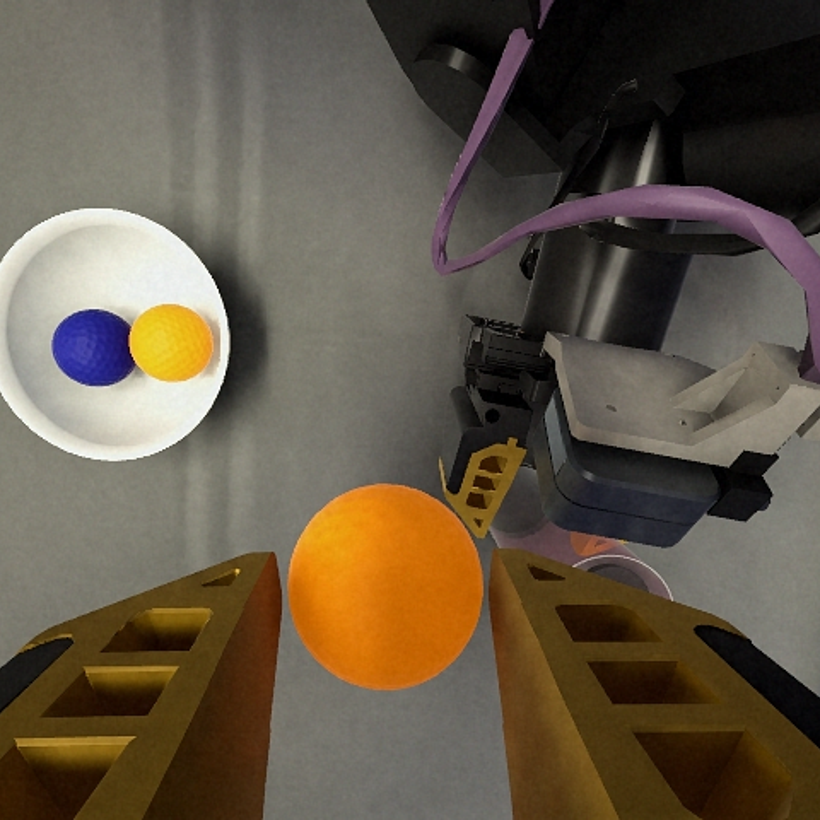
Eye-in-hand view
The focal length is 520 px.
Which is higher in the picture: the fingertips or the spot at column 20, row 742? In the picture, the fingertips appear higher than the spot at column 20, row 742.
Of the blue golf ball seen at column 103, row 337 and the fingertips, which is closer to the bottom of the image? The fingertips are closer to the bottom edge than the blue golf ball seen at column 103, row 337.
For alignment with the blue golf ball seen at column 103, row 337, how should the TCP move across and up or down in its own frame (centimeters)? Move the gripper 13.3 cm to the left and 2.0 cm down.
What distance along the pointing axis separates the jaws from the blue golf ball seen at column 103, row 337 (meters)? I'd say 0.161 m.
